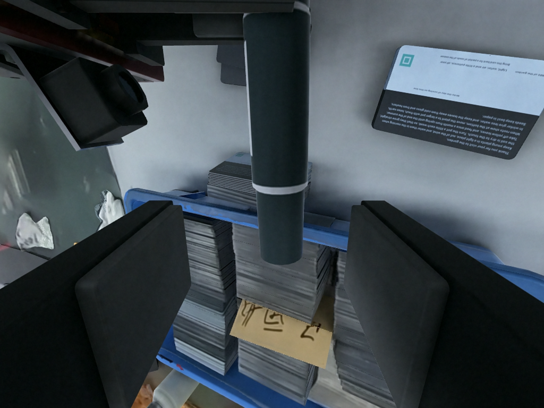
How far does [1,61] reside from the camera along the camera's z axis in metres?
0.079

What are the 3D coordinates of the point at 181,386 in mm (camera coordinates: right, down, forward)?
(-124, 251, 342)

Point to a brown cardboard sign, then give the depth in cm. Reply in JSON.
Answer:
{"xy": [313, 336], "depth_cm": 22.3}

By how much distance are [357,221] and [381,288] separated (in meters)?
0.019

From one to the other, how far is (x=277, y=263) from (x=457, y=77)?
16.1 cm

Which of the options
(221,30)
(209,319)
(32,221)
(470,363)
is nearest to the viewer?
(470,363)

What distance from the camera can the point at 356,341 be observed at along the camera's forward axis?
0.213 metres

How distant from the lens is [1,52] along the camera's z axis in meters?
0.081

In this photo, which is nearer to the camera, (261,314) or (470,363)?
(470,363)

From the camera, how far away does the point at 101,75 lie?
0.284 feet

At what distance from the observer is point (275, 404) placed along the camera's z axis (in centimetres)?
30.0

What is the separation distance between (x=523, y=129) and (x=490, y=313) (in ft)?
0.596

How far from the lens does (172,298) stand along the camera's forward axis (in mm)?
63

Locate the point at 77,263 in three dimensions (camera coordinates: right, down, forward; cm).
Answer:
(-3.0, 0.9, 3.9)

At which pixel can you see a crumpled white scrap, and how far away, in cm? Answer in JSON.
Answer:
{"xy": [33, 235], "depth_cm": 58.5}

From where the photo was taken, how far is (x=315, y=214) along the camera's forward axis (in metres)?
0.246

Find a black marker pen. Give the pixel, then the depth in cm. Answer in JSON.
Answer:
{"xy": [287, 175], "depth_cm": 9.3}

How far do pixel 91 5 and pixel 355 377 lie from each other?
0.953ft

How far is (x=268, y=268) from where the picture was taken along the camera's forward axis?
23.3cm

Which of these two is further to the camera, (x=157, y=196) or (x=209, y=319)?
(x=209, y=319)
